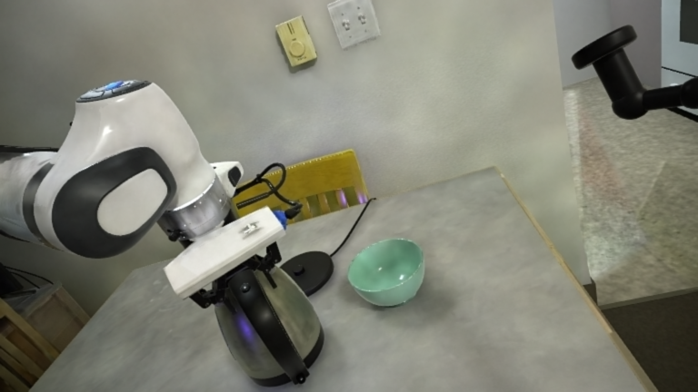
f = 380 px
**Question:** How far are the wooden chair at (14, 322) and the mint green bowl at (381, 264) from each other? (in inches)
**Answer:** 49.9 inches

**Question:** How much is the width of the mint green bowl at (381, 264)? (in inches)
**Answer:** 5.8 inches

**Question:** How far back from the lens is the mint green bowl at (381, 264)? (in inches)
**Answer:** 31.2 inches

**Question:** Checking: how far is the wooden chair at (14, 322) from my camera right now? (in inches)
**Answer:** 49.0 inches

